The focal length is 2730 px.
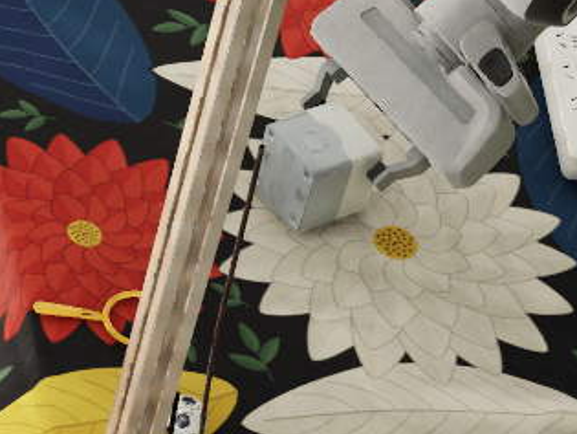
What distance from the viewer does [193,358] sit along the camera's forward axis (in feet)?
6.998

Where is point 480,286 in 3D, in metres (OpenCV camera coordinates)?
(0.159, 0.057, 2.258)

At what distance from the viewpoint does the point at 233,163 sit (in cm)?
164.8

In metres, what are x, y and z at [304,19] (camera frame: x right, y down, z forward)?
(0.015, -0.178, 2.445)

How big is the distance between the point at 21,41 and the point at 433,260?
40.4 centimetres

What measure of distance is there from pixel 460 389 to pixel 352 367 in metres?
0.088

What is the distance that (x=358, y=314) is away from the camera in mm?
2205

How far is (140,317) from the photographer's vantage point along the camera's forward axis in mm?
1792

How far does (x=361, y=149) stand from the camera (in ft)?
7.339

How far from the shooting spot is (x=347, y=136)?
2.244 meters

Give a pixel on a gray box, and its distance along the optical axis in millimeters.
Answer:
(310, 145), 2227 millimeters

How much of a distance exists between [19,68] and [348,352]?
39.0cm

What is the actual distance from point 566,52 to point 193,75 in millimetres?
344

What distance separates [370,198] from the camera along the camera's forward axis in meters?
2.302

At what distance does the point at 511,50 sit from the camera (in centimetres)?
223.3
